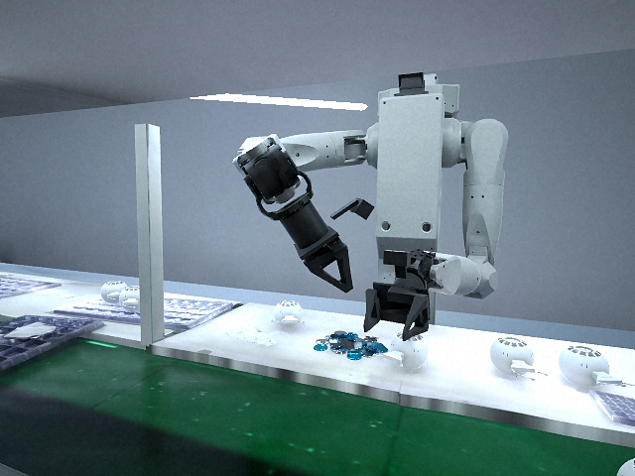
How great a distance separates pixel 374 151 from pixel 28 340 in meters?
1.004

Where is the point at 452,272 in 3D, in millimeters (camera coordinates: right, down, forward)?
(300, 76, 803)

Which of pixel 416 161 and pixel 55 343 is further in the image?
pixel 416 161

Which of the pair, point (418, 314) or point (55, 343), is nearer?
point (418, 314)

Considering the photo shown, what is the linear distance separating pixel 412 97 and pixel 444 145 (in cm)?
17.3

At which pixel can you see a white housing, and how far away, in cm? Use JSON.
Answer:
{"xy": [592, 362], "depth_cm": 53.9}

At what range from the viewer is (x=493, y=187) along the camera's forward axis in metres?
1.073

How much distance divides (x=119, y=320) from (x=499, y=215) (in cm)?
106.7

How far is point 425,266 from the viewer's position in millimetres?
730

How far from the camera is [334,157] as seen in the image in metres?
1.145

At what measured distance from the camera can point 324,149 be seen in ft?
3.619

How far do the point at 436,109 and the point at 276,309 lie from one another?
72.0cm

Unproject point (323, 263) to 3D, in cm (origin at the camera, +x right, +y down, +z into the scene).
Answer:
(1.0, 3.9, 55.3)

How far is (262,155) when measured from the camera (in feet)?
1.726

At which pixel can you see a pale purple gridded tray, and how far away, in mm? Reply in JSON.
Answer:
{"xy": [183, 308], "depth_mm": 921}

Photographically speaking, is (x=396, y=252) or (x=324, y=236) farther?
(x=396, y=252)

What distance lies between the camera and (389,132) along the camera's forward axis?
108.6cm

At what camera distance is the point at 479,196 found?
1082mm

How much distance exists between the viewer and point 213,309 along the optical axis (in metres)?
0.912
